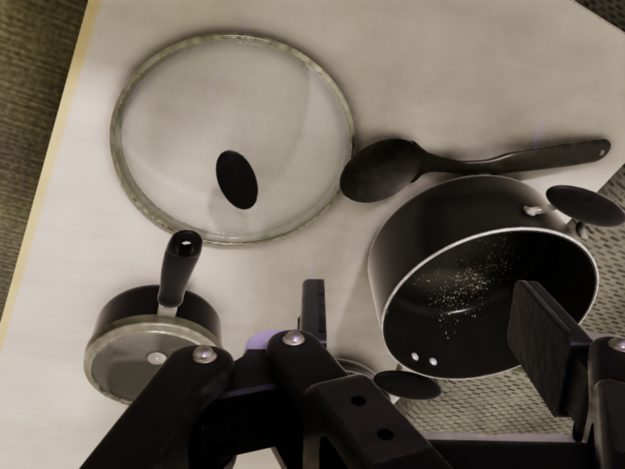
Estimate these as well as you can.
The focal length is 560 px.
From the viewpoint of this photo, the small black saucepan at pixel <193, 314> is 24 in away.
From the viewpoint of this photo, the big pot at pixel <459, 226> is 21 in away.
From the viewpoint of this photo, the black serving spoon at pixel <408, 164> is 22 in away.
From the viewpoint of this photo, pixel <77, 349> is 27 in away.
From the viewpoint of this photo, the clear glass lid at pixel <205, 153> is 20 in away.
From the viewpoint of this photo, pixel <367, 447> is 3 in away.
